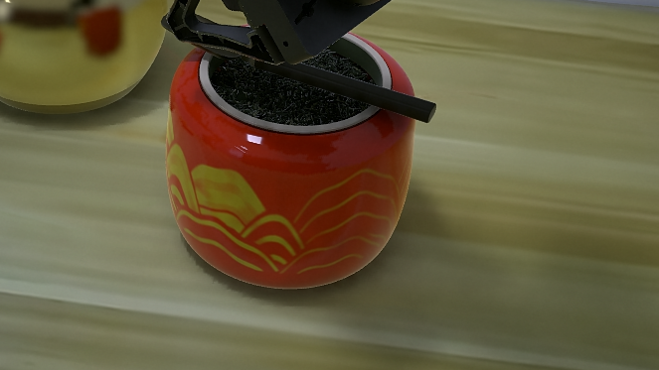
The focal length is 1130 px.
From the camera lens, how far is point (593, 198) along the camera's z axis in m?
0.658

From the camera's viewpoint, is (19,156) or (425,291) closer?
(425,291)

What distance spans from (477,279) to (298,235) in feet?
0.369

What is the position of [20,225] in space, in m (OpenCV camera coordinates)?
(-0.165, 0.022, 0.600)

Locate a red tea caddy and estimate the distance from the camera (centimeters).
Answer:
[250,224], 54.0 centimeters

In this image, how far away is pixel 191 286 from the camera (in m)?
0.577

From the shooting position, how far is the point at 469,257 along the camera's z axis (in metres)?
0.611

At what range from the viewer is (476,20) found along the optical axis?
2.619 feet

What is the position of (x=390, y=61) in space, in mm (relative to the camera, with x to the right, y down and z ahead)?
(31, -64, 578)

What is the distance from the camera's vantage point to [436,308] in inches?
22.84

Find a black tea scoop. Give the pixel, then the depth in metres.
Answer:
(392, 100), 0.533 metres

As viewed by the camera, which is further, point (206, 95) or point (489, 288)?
point (489, 288)

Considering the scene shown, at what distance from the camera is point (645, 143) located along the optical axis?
70.4 cm

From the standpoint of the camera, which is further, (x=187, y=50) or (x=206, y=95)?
(x=187, y=50)

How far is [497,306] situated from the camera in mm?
585

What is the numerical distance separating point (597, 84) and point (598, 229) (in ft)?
0.481

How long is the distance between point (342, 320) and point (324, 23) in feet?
0.601

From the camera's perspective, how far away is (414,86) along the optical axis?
0.729 metres

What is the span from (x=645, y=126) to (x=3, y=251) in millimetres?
399
